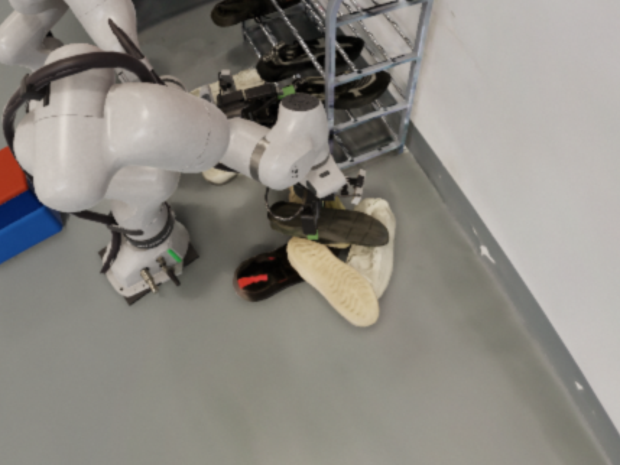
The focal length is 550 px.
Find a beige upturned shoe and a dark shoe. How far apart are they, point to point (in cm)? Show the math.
Beige upturned shoe: at (338, 286), depth ≈ 117.6 cm
Dark shoe: at (344, 231), depth ≈ 117.9 cm
Offset in the image plane ≈ 11.9 cm
Depth offset = 117.9 − 117.6 = 0.3 cm
Total distance = √(offset in the image plane² + depth offset²) = √(11.9² + 0.3²) = 11.9 cm
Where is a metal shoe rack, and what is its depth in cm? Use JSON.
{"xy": [336, 81], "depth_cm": 101.2}
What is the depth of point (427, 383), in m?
1.16
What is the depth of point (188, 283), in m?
1.21
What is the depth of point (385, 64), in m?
1.04
